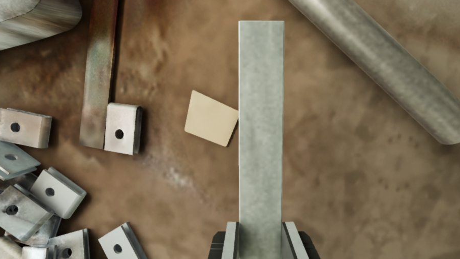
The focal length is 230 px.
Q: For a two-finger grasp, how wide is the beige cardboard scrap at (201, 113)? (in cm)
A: 4.1
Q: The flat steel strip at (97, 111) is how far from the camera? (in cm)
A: 20.3
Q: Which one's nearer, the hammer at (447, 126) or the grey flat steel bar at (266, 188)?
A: grey flat steel bar
